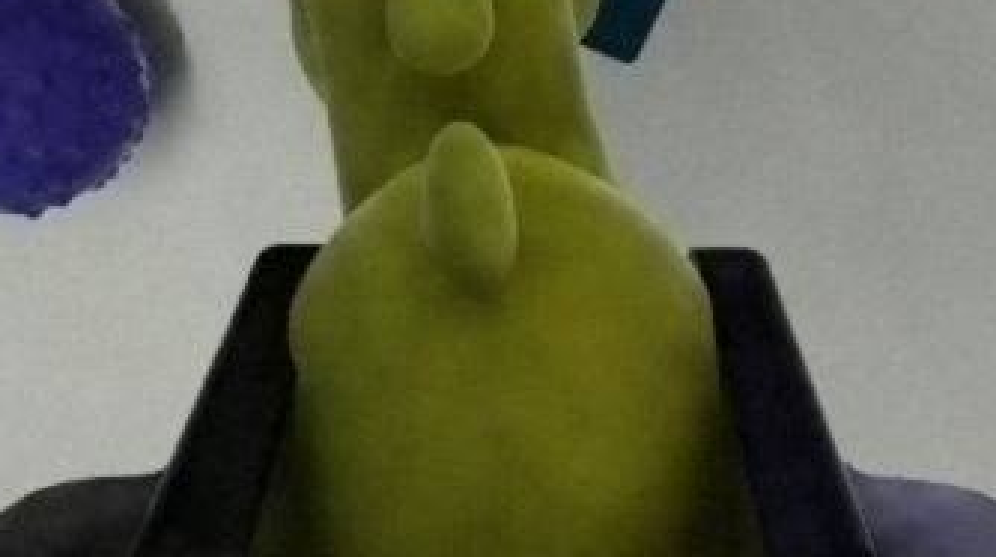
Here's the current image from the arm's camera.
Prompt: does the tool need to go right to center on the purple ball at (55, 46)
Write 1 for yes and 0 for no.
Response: 0

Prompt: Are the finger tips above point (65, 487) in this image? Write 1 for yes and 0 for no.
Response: 1

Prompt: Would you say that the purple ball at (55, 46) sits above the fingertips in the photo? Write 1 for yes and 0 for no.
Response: 1

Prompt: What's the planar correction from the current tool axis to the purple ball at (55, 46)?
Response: left 13.8 centimetres, then down 5.9 centimetres

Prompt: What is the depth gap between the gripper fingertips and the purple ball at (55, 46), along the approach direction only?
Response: 22.3 centimetres

